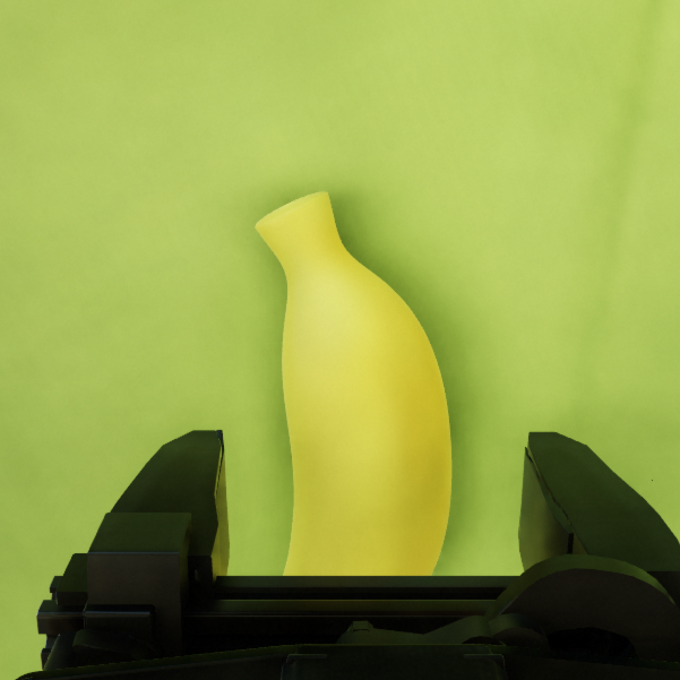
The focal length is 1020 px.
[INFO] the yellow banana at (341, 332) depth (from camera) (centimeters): 18.3
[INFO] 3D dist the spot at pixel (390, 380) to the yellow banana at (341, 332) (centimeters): 1.3
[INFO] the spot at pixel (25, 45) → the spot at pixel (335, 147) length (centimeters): 6.1
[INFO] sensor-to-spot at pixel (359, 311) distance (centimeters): 18.4
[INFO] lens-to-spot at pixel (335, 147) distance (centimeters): 19.6
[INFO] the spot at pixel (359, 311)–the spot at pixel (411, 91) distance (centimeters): 4.4
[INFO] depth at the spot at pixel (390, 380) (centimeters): 18.4
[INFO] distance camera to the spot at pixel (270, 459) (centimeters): 21.8
